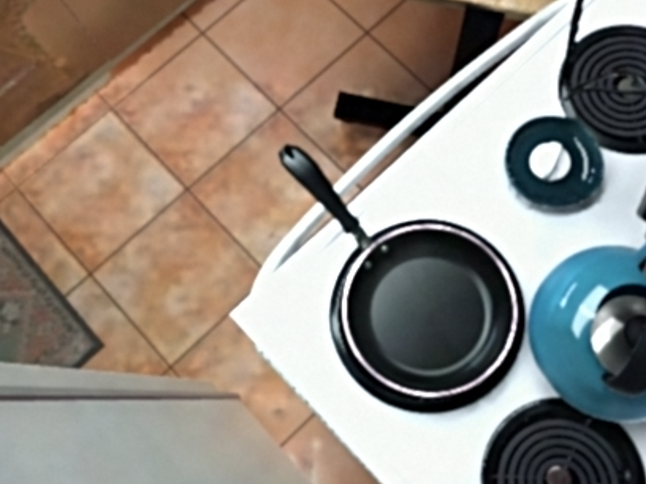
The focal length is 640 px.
### How far from the camera would you say the white knob at (543, 165) is, in millimetres? Spell it out.
Eight hundred thirteen millimetres

### Let me know the depth of the black frying pan at (448, 332). Use millimetres. Spell it out.
Seven hundred seventy-three millimetres

### Which of the two, the small dark teal dish at (578, 147) or the oven door handle at (463, 79), is further from the camera?
The oven door handle

### How far from the camera would you say the blue kettle at (570, 283) is, in millimetres? Spell it out.
Six hundred ninety-nine millimetres

### I need to know if the surface at (273, 336) is closer than 2000 millimetres to the camera.
Yes

